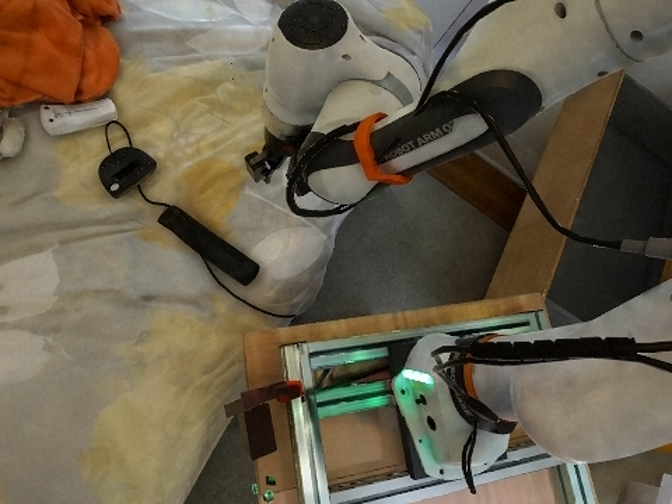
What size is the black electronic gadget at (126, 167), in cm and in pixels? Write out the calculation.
Physical span ≈ 9.7 cm
Endpoints: (103, 184), (146, 153)
Span in pixels = √((146 − 103)² + (184 − 153)²) = 53 px
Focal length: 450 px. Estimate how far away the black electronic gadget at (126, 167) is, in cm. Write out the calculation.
Distance = focal length × physical span / span in pixels = 450 × 9.7 / 53 = 82.4 cm
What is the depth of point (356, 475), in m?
0.723
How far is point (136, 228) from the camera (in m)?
0.819
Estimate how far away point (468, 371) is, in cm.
59.6
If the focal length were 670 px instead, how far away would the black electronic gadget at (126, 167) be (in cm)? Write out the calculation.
Distance = focal length × physical span / span in pixels = 670 × 9.7 / 53 = 122.6 cm
